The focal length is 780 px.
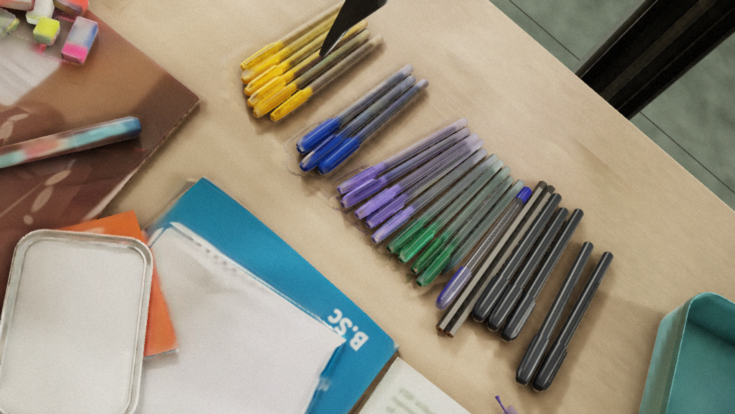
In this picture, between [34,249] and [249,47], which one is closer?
[34,249]

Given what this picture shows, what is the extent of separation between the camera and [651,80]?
100.7cm

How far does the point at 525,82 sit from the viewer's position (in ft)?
2.392

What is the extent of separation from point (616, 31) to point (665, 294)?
0.447m

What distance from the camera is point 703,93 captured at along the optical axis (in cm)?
188.1

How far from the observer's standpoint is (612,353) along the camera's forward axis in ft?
2.096

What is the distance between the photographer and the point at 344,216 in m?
0.615

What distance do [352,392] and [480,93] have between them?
0.304 meters

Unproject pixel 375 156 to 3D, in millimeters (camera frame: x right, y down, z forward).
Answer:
(7, -42, 647)

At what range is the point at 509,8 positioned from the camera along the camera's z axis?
5.903 ft

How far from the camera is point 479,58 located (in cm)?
72.4

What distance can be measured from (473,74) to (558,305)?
226mm

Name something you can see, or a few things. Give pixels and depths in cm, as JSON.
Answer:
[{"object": "green pen", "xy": [410, 249], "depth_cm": 61.0}, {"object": "grey pen", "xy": [462, 312], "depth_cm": 60.4}, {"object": "purple pen", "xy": [383, 210], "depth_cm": 61.7}, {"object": "blue capped clear pen", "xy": [493, 234], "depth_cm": 63.9}, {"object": "blue textbook", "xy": [299, 287], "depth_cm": 57.4}, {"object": "yellow pen", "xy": [302, 67], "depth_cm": 65.0}]

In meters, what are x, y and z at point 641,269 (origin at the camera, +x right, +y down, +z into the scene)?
(0.241, 0.055, 0.682)

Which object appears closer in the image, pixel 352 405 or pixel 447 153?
pixel 352 405

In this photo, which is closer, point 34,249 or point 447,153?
point 34,249

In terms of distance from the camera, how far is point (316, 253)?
0.595m

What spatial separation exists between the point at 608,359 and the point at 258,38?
39.5 centimetres
